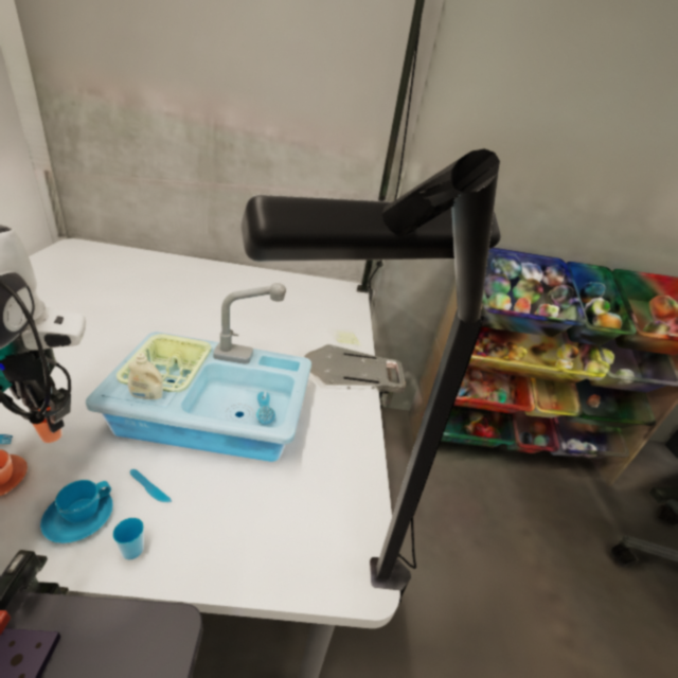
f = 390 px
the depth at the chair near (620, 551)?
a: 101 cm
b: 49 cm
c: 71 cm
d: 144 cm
d

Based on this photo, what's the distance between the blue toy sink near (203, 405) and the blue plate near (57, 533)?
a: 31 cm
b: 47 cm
a

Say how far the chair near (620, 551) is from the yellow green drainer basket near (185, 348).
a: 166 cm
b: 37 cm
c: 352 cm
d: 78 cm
a

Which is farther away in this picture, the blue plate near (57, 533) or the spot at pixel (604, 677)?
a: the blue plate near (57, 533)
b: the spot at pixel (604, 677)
b

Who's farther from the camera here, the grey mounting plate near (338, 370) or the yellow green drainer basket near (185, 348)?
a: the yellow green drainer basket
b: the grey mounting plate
b

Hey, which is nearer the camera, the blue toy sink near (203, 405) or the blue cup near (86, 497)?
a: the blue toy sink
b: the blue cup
b

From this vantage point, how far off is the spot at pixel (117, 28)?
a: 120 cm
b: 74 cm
a

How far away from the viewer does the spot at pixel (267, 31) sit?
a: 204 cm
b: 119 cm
b

